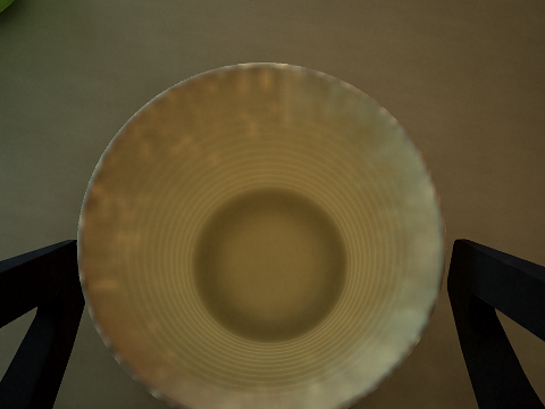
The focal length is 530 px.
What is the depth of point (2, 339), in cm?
19.0
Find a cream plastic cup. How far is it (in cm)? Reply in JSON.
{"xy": [279, 220], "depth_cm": 19.5}
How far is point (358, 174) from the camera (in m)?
0.144
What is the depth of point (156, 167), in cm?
13.4
